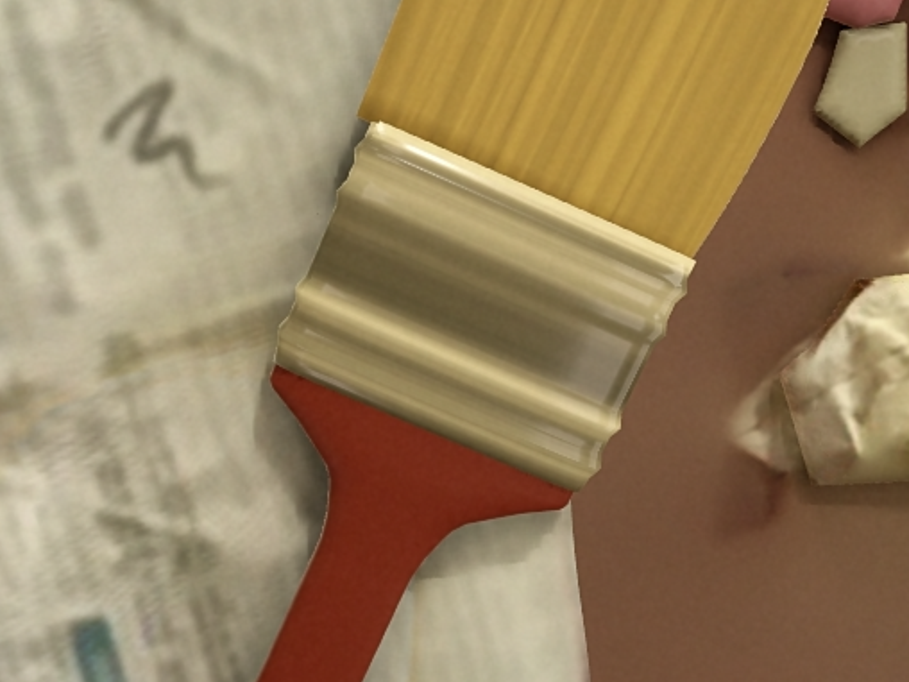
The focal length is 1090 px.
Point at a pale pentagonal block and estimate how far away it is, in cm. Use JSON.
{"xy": [872, 65], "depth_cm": 87.8}
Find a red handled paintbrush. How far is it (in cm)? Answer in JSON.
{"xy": [646, 40], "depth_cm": 15.8}
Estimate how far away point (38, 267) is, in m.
0.18
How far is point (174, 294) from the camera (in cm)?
18.0
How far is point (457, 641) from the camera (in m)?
0.19
